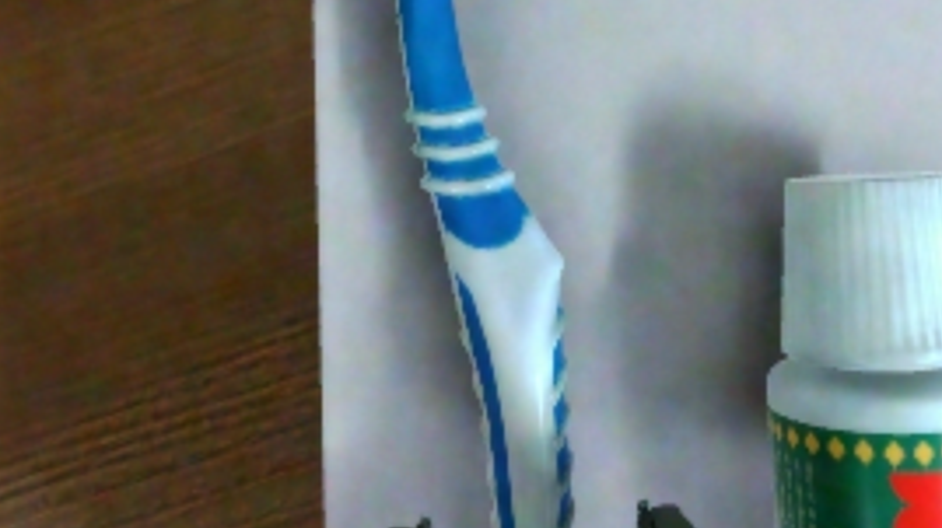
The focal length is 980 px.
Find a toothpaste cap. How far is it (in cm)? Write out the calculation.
Pixel: (845, 239)
Opposite edges: (878, 172), (878, 369)
Size in pixels = 369 - 172 = 197 px
Actual size ≈ 1.8 cm
Distance = focal length * actual size / size in pixels = 980 * 1.8 / 197 = 9.0 cm
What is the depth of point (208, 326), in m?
0.200
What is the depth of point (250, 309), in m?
0.200
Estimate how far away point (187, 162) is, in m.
0.201
